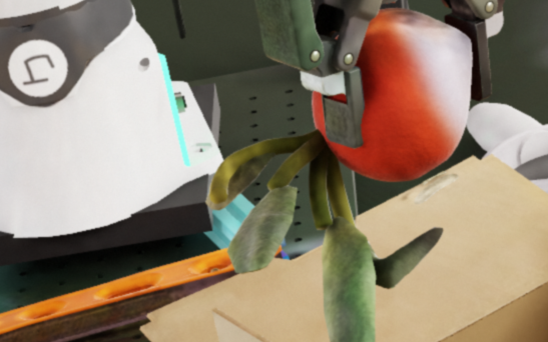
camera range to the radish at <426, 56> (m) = 1.79
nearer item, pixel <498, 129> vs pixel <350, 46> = pixel <350, 46>
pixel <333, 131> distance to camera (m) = 1.79
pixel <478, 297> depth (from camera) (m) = 1.91
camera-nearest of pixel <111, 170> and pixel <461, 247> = pixel <461, 247>
